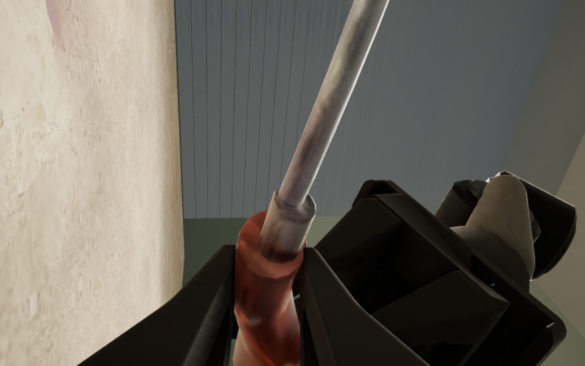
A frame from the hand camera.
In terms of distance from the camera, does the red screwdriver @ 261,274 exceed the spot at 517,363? No.
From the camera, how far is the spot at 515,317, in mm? Approx. 177 millimeters.
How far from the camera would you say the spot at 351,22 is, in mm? Approx. 75 millimeters.
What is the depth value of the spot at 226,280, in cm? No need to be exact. Approx. 9 centimeters.
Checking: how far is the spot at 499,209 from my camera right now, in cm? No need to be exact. Approx. 25 centimeters.
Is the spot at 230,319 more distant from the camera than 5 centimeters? Yes.
